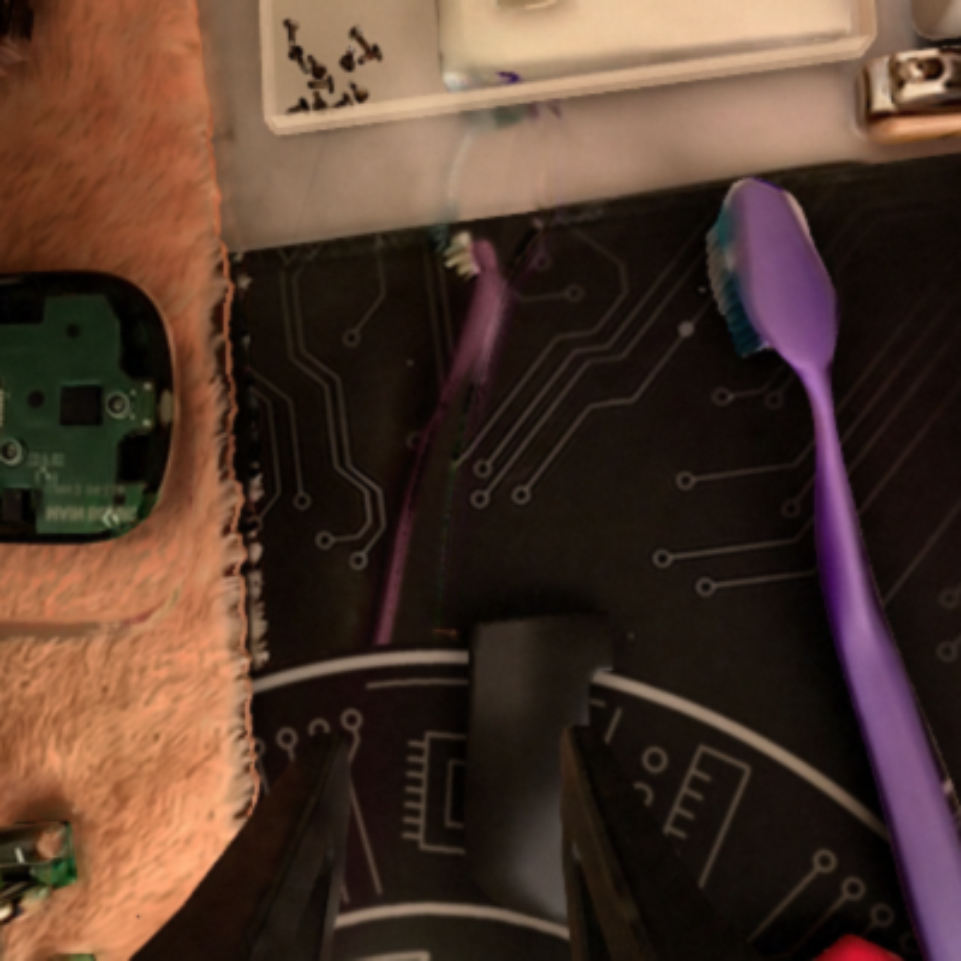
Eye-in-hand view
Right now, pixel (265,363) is 86 millimeters from the gripper tips.
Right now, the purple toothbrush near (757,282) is 93 millimeters from the gripper tips.
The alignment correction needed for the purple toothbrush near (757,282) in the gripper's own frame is 52 millimeters to the right and 63 millimeters up.
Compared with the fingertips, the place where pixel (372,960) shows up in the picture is lower.
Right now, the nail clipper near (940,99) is 147 millimeters from the gripper tips.
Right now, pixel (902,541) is 94 millimeters from the gripper tips.
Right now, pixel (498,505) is 48 millimeters from the gripper tips.
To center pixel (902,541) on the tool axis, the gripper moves 86 millimeters to the right and 16 millimeters up.
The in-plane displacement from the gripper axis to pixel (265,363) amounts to 40 millimeters to the left and 43 millimeters up.
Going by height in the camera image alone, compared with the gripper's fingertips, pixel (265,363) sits higher.
